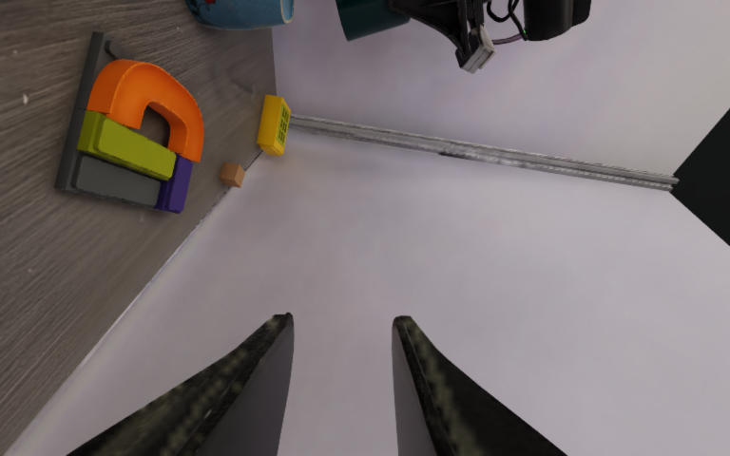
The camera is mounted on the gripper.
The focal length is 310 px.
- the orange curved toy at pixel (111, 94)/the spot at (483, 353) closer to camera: The orange curved toy at pixel (111, 94)
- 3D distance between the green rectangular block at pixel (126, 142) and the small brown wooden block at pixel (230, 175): 0.209 m
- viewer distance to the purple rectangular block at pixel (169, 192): 0.336 m
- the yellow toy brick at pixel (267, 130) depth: 0.594 m
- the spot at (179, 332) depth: 0.354 m
